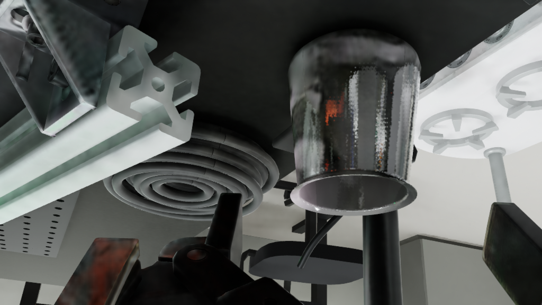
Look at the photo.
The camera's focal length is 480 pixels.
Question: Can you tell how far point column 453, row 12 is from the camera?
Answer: About 19.8 cm from the camera.

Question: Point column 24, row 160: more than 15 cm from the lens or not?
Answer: Yes.

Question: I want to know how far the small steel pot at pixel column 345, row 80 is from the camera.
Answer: It's 19.7 cm away.

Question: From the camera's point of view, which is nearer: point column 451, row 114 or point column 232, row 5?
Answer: I'd say point column 232, row 5.

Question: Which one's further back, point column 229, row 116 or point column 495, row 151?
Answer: Point column 495, row 151 sits farther back.

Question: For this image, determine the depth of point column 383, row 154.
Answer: Around 18.9 cm.

